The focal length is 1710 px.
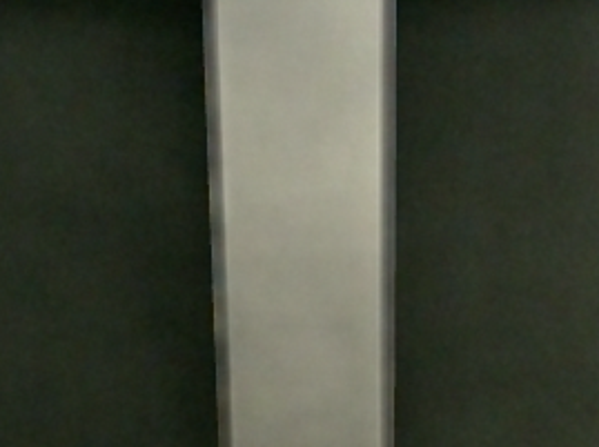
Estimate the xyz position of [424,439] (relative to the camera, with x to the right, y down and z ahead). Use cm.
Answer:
(1.4, 2.4, 19.0)

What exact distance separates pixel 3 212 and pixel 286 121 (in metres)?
0.047

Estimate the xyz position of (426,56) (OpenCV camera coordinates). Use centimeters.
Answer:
(1.3, -1.7, 17.6)

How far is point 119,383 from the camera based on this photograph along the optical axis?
190 mm

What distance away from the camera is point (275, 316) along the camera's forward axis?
155 millimetres

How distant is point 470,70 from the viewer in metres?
0.176

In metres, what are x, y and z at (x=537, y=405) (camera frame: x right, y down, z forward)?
(0.026, 0.020, 0.187)

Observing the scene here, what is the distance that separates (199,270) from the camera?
7.27 inches

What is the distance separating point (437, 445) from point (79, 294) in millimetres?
43

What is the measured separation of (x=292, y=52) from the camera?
14.7 cm

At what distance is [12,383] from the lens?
0.190m

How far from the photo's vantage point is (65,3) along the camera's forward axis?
6.94 inches

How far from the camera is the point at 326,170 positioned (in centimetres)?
15.0

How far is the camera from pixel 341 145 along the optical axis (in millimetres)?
149
